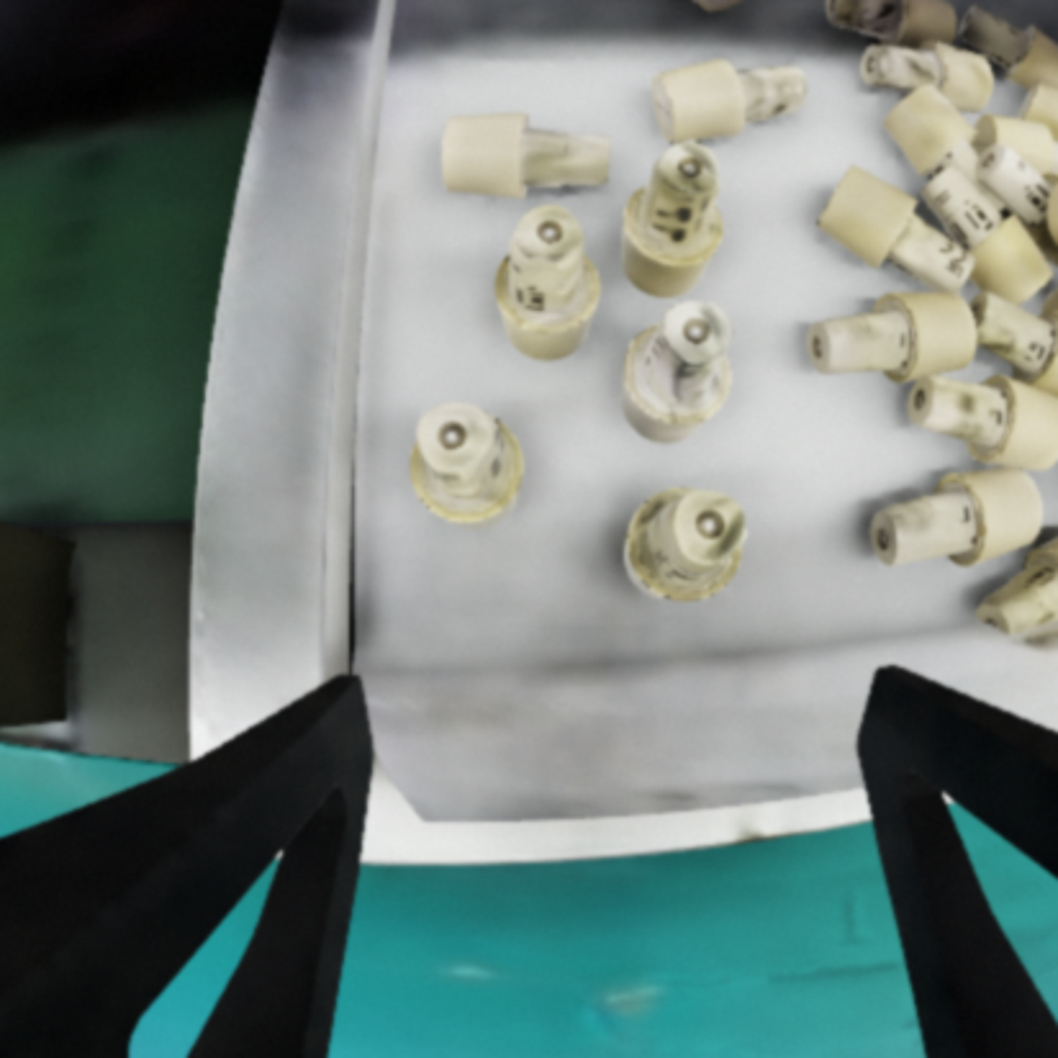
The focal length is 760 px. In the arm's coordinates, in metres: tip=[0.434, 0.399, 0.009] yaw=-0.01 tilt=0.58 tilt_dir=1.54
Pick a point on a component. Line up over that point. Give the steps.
Component: pixel (984, 512)
Spot straight below the gripper: (597, 686)
Offset right in the picture ≈ 0.084 m
Offset up in the picture ≈ 0.032 m
Picture right, in the arm's axes = (cos(yaw), sin(yaw)) = (cos(-0.01), sin(-0.01)) = (1.000, -0.010)
Picture up, in the arm's axes = (-sin(yaw), cos(yaw)) = (0.010, 1.000)
Move = offset right · picture right + offset up · picture up = 0.084 · (1.000, -0.010) + 0.032 · (0.010, 1.000) = (0.084, 0.031) m
Goal = tip + move = (0.434, 0.399) + (0.084, 0.031) = (0.518, 0.430) m
Length of the move = √(0.084² + 0.031²) = 0.090 m
Lined up before moving (within 0.02 m)? 0.090 ≥ 0.02, so no
